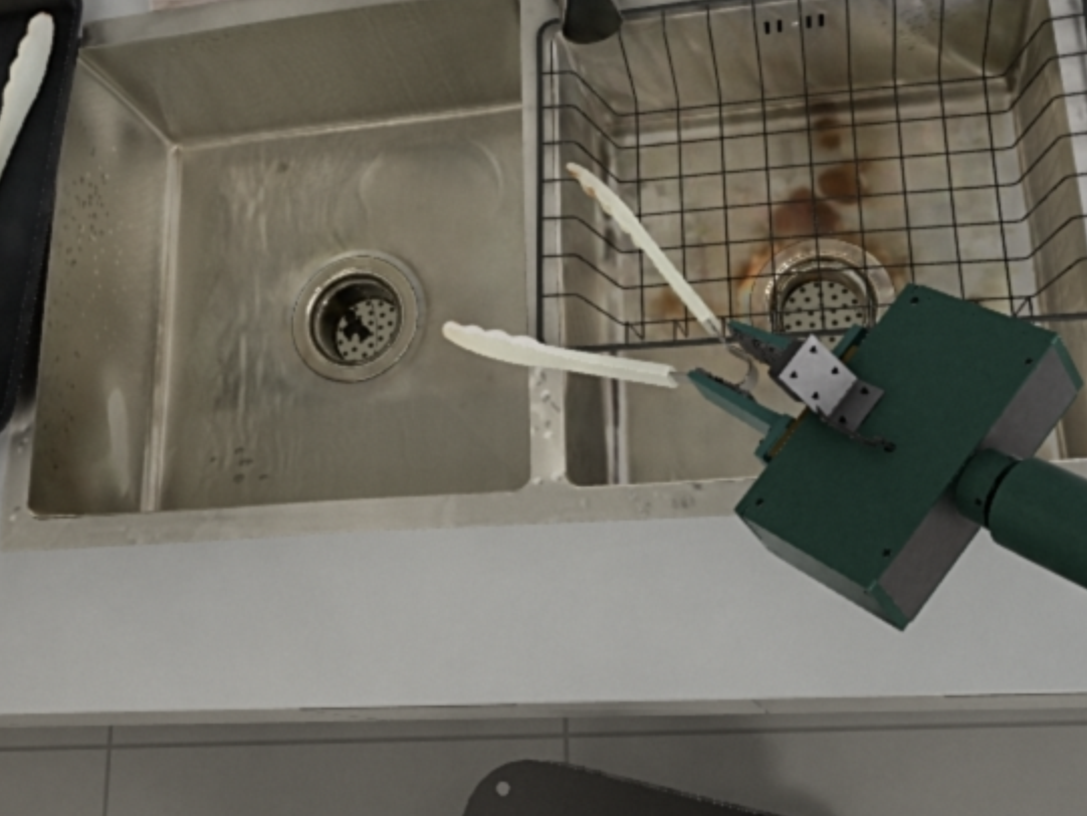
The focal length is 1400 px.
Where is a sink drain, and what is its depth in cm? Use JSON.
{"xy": [302, 334], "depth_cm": 118.8}
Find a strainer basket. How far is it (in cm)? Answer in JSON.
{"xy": [374, 300], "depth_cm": 123.3}
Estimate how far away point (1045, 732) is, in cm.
156.6
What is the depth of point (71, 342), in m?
1.076
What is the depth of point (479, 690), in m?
0.882
